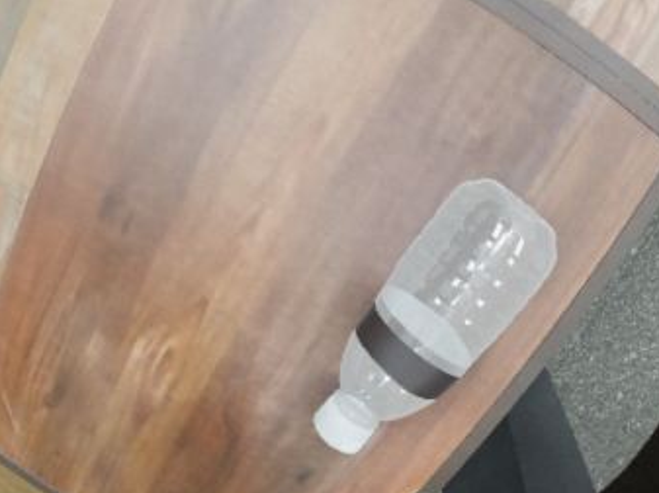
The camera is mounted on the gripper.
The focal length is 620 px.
- shallower of the spot at pixel (507, 372) and the clear bottle located at (403, 343): the clear bottle located at (403, 343)
- farthest of the spot at pixel (223, 458) and the spot at pixel (65, 65): the spot at pixel (223, 458)
- the spot at pixel (22, 118) depth (from camera): 345mm
- the spot at pixel (73, 218) depth estimate: 358mm
- viewer distance to the spot at pixel (257, 448): 384mm
- the spot at pixel (55, 179) camera distance: 352mm
- the clear bottle located at (403, 343) / the spot at pixel (22, 118) distance: 263mm
